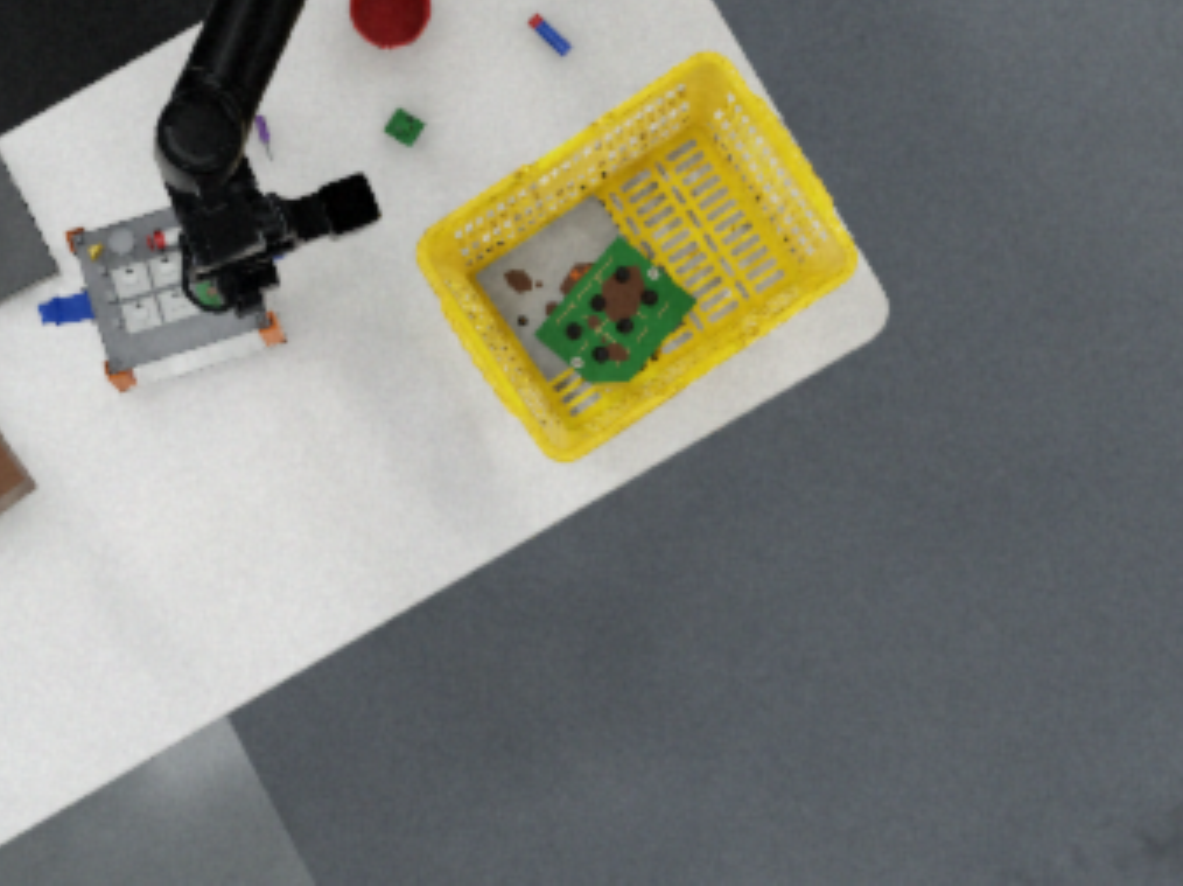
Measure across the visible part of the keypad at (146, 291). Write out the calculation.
Real size ~ 13.4 cm
Edge pixels: (125, 220), (166, 356)
Size in the image = sqrt((166 - 125)**2 + (356 - 220)**2) = 142 px
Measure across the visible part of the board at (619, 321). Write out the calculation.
Real size ~ 10.0 cm
Edge pixels: (575, 284), (654, 351)
Size in the image = sqrt((654 - 575)**2 + (351 - 284)**2) = 104 px
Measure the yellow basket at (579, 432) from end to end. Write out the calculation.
Real size ~ 36.4 cm
Edge pixels: (473, 363), (798, 147)
Size in the image = sqrt((798 - 473)**2 + (363 - 147)**2) = 390 px
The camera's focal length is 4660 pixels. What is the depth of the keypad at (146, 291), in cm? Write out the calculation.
Depth = focal length * real size / size in the image = 4660 * 13.4 / 142 = 439.7 cm
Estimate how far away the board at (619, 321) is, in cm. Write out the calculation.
Depth = focal length * real size / size in the image = 4660 * 10.0 / 104 = 448.1 cm
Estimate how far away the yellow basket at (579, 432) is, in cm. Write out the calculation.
Depth = focal length * real size / size in the image = 4660 * 36.4 / 390 = 434.9 cm
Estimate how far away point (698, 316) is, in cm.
451.7
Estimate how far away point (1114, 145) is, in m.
5.23
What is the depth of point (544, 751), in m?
5.13
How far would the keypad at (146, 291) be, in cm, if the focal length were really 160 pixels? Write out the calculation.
Depth = focal length * real size / size in the image = 160 * 13.4 / 142 = 15.1 cm
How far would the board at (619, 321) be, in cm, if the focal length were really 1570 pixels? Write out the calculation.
Depth = focal length * real size / size in the image = 1570 * 10.0 / 104 = 151.0 cm
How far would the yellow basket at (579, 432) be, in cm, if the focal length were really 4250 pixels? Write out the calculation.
Depth = focal length * real size / size in the image = 4250 * 36.4 / 390 = 396.7 cm
